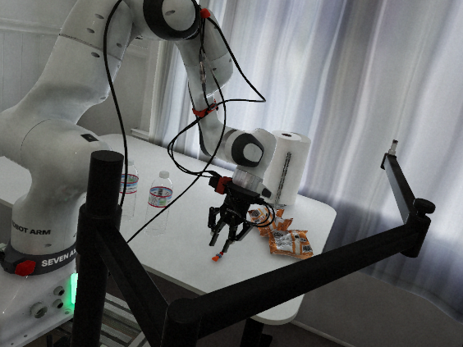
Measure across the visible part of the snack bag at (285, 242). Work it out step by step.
Real size ≈ 13.3 cm
Opposite edges: (268, 242), (310, 244)
Apparent size = √((310 - 268)² + (244 - 242)²) = 42 px
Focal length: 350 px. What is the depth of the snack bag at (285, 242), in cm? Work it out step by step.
Distance from the camera = focal length × real size / apparent size = 350 × 13.3 / 42 = 110.8 cm
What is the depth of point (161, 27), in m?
0.64
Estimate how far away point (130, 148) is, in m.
1.68
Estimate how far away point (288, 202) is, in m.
1.42
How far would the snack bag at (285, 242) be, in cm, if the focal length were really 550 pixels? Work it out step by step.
Distance from the camera = focal length × real size / apparent size = 550 × 13.3 / 42 = 174.2 cm
